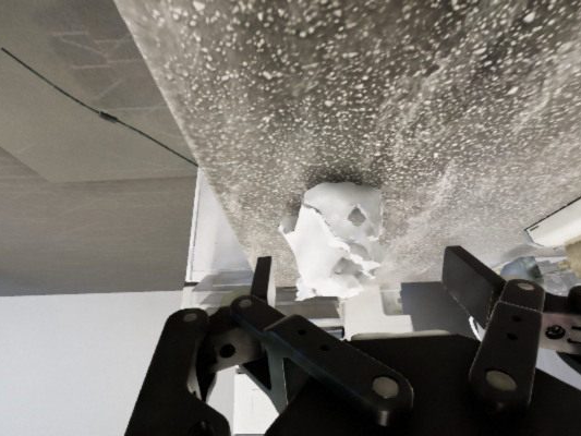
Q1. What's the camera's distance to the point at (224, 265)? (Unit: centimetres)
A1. Roughly 100.3 centimeters from the viewpoint.

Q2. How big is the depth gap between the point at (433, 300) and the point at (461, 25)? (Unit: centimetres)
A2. That's about 115.2 centimeters.

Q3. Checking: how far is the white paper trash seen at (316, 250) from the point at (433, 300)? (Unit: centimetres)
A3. Approximately 121.7 centimeters.

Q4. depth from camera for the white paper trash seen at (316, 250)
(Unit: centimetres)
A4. Somewhere near 25.9 centimeters.

